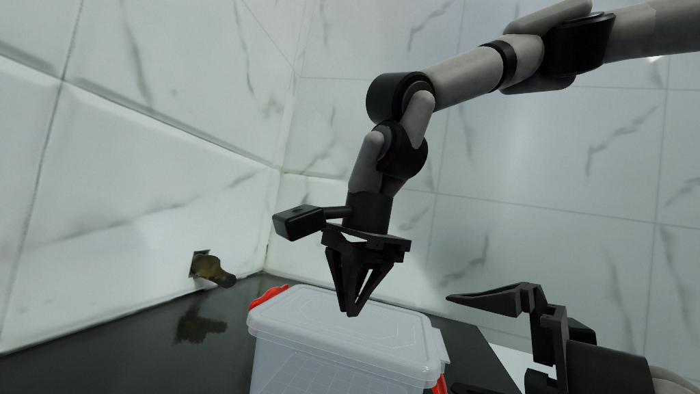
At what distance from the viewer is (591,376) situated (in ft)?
0.618

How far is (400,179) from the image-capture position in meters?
0.301

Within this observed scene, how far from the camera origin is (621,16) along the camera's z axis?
0.327m

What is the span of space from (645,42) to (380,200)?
411mm

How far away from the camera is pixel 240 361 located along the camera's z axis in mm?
331

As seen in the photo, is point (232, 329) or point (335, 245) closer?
point (335, 245)

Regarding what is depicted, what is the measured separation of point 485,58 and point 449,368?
0.450m

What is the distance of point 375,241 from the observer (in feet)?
0.829

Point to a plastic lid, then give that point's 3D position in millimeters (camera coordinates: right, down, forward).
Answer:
(377, 339), at (28, 145, 257)

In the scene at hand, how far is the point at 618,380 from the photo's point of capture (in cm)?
18.0

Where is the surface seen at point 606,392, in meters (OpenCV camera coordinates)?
(0.183, 0.139, 0.181)

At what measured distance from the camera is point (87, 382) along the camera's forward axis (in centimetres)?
25.7

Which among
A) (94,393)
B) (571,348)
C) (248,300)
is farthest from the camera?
(248,300)

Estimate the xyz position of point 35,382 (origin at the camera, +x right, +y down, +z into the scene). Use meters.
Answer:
(-0.307, 0.181, 0.247)

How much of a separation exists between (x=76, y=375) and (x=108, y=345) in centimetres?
5.7

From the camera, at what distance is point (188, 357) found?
1.054 ft

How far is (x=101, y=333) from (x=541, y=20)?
0.719 m

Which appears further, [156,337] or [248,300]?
[248,300]
